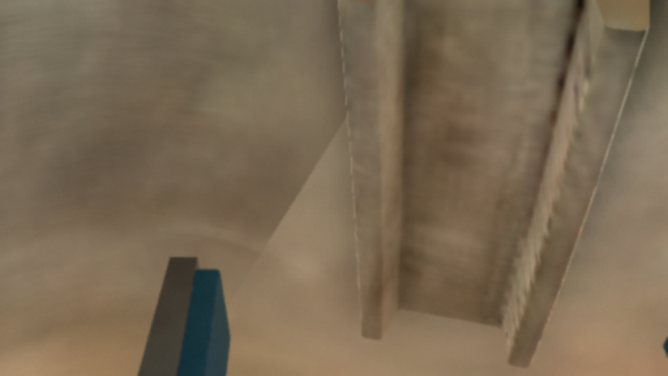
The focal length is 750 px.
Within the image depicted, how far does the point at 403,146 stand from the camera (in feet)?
0.338

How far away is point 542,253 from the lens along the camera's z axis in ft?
0.344

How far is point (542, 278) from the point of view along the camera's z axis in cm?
10.9

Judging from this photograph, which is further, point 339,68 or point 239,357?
point 239,357

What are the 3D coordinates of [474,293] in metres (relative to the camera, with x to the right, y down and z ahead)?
(0.024, 0.018, 0.131)

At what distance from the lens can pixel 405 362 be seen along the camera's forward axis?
0.179 meters

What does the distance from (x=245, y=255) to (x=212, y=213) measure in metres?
0.016

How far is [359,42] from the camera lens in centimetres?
8.0

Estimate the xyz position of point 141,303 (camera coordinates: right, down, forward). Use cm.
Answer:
(-4.4, 2.7, 17.3)

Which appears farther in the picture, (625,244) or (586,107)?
(625,244)

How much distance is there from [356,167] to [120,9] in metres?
0.035

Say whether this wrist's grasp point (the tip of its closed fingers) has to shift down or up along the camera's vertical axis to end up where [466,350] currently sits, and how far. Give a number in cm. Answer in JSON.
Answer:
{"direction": "down", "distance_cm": 2.0}

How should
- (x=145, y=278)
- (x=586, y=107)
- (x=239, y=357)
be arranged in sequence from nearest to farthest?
1. (x=586, y=107)
2. (x=145, y=278)
3. (x=239, y=357)

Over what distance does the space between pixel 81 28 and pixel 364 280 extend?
0.195ft

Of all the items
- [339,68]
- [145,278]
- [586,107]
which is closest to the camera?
[586,107]

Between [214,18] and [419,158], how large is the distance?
0.111 feet

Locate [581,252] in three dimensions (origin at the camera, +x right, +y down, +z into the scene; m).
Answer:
(0.042, 0.011, 0.127)

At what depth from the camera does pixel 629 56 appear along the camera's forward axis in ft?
0.241

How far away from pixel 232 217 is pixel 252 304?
37 mm

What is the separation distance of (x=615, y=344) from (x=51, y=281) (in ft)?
0.369

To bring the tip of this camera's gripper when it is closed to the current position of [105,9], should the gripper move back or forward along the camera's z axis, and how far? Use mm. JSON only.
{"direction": "back", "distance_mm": 18}

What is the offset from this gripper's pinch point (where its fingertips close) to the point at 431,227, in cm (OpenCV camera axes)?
(-0.1, -1.0, 1.5)

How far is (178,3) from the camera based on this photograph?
8.9 centimetres

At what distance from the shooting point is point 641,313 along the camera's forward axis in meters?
0.140

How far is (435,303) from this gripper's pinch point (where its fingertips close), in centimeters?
3.5

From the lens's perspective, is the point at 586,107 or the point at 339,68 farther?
the point at 339,68

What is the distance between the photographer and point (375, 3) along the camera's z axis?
0.251ft
